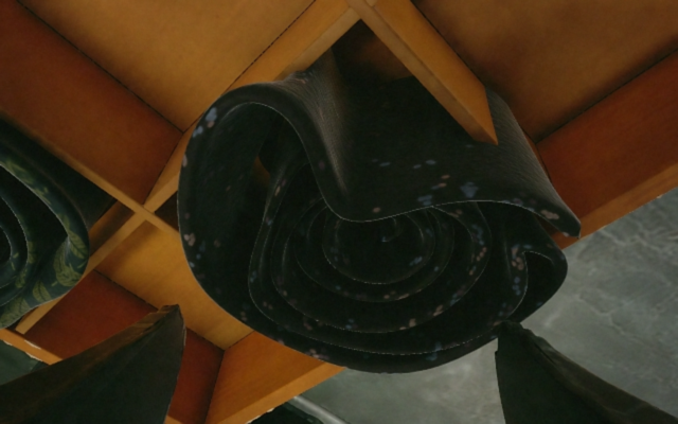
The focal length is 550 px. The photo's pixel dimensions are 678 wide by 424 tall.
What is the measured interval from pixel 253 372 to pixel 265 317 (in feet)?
0.267

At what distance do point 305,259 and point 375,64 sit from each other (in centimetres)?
6.5

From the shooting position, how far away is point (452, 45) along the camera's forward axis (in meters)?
0.168

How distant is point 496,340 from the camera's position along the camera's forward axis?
0.258m

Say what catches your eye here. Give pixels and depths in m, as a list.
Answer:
- rolled black necktie [417,242]: 0.162 m

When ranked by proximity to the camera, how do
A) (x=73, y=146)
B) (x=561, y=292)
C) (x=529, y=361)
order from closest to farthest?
(x=529, y=361), (x=73, y=146), (x=561, y=292)

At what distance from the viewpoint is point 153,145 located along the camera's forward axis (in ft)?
0.580

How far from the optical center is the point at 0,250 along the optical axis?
0.169 meters

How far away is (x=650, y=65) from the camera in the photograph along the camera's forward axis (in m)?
0.168

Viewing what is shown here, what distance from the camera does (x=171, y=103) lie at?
185 mm

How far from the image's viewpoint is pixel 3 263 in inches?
6.99

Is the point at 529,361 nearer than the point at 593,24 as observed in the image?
Yes

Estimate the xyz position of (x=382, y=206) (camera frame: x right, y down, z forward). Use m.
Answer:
(0.010, -0.001, 0.125)

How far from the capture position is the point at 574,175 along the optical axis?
16.3 centimetres

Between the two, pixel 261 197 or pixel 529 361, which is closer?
pixel 529 361

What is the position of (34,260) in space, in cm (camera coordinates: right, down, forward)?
(-9.2, 1.4, 16.6)

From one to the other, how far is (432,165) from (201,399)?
0.164m

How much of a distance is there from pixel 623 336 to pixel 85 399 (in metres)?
0.234
